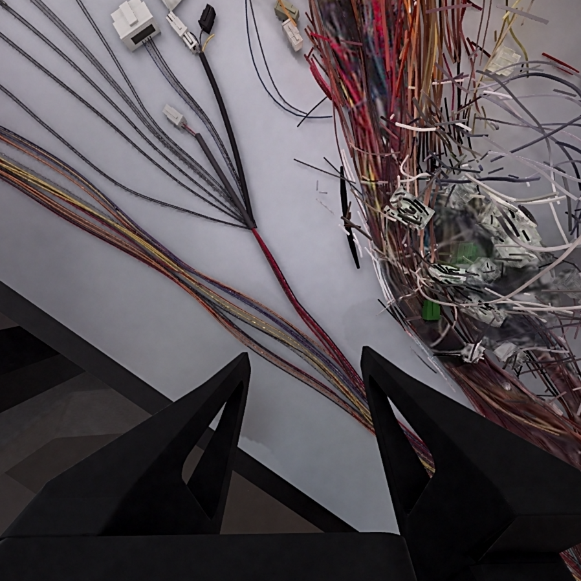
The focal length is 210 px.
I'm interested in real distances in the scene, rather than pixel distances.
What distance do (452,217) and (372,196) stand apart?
0.087m

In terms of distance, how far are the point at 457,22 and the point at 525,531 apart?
35.6 centimetres

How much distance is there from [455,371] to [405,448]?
21.2 centimetres

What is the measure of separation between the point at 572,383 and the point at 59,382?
964mm

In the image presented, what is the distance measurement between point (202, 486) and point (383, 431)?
7.4 cm

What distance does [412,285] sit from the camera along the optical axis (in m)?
0.218

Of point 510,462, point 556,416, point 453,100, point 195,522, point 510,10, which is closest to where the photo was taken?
point 510,462

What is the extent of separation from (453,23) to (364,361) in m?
0.320

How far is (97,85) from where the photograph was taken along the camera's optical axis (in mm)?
230

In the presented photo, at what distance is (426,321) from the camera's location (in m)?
0.220

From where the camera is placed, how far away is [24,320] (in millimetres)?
268

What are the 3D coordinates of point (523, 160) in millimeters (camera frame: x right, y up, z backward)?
(127, 69, -108)

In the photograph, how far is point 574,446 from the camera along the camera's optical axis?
222 mm

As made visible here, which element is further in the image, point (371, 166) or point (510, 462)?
point (371, 166)

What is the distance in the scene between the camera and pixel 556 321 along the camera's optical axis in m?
0.214

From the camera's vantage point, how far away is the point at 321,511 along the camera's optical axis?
0.897ft

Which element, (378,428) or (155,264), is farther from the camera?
(155,264)

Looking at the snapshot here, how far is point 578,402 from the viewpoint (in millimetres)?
220

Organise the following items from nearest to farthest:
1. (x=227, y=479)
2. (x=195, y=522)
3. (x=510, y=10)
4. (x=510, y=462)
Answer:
1. (x=510, y=462)
2. (x=195, y=522)
3. (x=227, y=479)
4. (x=510, y=10)

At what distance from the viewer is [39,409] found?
0.569m

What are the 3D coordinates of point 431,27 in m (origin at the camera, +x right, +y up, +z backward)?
(0.106, 0.190, -0.159)

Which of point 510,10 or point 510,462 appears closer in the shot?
point 510,462

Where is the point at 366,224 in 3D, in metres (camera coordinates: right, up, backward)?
(0.086, 0.069, -0.227)
